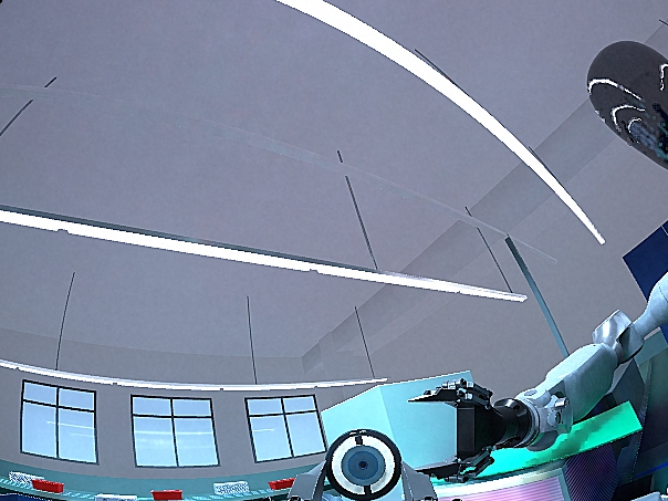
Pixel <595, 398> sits 356 millimetres from the camera.
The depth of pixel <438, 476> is 215 millimetres.
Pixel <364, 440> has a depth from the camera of 174 millimetres.
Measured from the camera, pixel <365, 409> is 864 millimetres away.
